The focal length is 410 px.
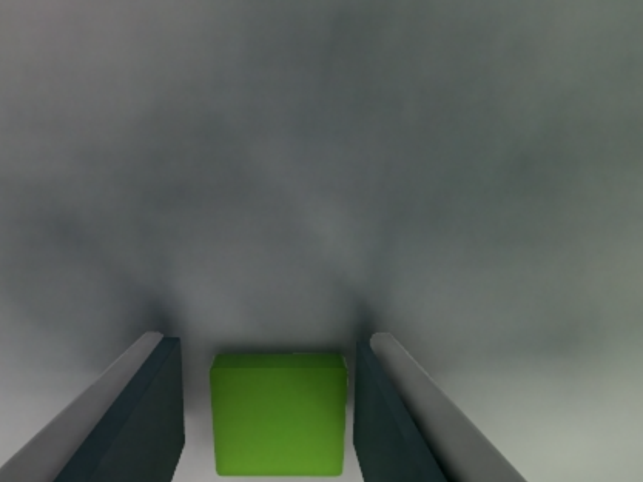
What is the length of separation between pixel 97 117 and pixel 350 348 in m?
0.061

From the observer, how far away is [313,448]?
3.12 inches

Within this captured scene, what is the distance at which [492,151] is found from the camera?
7.3 centimetres

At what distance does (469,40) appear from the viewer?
0.067 metres

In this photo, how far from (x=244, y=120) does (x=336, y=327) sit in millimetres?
41

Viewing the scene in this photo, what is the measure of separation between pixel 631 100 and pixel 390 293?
4.9 cm

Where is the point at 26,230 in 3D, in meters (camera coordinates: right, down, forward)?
(-0.053, -0.002, 0.068)

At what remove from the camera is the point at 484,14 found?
6.7 centimetres

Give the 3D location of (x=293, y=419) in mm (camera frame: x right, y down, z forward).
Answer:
(-6, 34, 77)

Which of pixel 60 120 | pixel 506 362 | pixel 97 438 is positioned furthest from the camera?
pixel 506 362

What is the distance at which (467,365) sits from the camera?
8.4 cm

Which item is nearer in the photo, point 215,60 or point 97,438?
point 97,438

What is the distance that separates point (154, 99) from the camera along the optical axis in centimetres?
6.4

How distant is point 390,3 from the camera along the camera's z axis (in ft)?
0.213

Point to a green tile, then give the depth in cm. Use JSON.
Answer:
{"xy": [252, 425], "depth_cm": 7.7}

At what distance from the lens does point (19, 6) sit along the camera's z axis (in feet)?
0.193

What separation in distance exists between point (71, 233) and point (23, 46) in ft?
0.099

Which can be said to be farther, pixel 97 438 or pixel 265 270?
pixel 265 270
